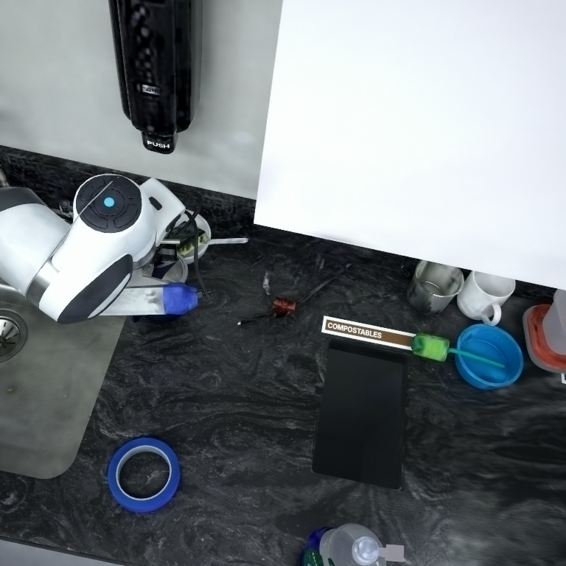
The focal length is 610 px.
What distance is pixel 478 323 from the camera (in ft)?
3.792

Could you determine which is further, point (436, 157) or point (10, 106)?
point (10, 106)

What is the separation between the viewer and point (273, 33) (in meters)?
0.824

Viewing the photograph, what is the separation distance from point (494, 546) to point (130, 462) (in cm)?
57.5

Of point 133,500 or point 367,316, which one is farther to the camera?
point 367,316

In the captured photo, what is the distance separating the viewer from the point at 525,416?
106.5cm

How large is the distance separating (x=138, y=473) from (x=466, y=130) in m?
0.710

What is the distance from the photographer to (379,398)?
1.534 metres

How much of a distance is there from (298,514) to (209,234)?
0.505 m

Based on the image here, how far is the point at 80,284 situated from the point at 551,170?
48.3cm

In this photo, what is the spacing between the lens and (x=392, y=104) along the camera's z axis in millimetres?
483

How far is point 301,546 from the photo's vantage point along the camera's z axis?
90.8cm

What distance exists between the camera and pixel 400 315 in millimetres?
1143

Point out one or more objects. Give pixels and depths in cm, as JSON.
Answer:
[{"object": "green scrub brush", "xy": [421, 344], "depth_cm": 106.2}, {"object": "red lidded food tub", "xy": [553, 362], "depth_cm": 106.2}, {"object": "blue tape roll", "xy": [115, 488], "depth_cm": 89.6}]

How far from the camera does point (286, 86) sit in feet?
1.595

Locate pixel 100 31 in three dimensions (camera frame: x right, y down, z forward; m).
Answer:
(-0.259, -0.357, 0.869)

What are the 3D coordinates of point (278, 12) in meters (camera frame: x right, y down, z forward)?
(-0.005, -0.352, 0.797)

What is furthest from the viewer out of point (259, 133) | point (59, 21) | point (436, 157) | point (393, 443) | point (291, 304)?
point (393, 443)
